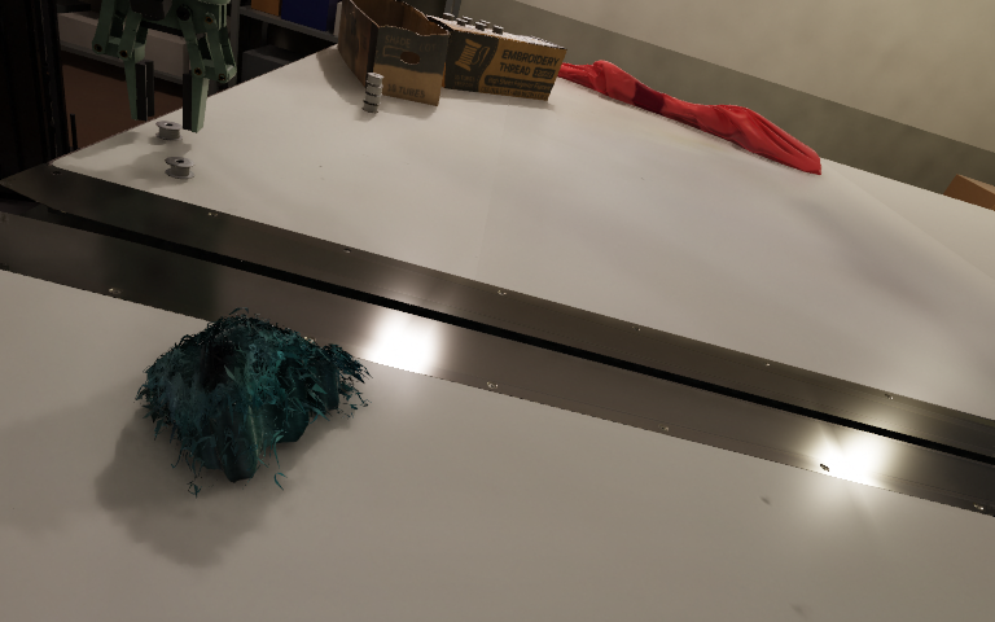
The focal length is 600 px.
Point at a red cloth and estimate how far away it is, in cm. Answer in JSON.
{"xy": [634, 91], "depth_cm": 144.9}
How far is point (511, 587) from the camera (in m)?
0.260
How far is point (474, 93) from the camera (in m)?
1.096
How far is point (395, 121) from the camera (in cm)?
81.0
